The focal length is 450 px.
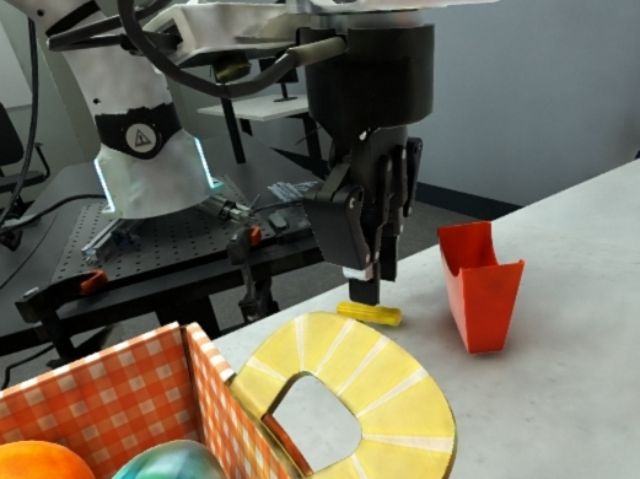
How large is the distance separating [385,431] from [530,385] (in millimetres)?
190

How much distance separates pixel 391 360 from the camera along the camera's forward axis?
4.70 inches

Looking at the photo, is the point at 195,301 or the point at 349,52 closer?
the point at 349,52

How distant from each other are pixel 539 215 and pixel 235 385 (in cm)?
44.0

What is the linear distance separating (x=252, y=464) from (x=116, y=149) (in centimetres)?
60.7

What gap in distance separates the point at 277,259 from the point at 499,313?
37.8 cm

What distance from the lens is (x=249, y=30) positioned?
0.841 ft

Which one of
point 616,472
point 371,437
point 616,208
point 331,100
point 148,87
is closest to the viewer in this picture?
point 371,437

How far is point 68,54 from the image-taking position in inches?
24.18

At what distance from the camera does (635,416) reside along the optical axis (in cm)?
21.9

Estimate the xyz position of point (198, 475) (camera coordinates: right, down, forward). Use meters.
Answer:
(-0.034, 0.066, 0.121)

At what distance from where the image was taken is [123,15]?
5.96 inches

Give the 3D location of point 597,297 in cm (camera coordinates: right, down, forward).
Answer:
(21.1, 4.5, 32.3)

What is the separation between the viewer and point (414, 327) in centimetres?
32.9

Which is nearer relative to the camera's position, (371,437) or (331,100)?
(371,437)

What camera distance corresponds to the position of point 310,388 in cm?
28.5

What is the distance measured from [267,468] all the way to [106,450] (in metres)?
0.089

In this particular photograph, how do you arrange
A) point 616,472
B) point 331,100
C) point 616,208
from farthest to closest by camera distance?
point 616,208, point 331,100, point 616,472

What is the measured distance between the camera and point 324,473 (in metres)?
0.104

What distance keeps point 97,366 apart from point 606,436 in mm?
240

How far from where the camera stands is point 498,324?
0.273 m

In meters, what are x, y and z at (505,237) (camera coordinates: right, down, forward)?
(0.190, -0.001, 0.446)

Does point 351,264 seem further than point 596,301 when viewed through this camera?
No
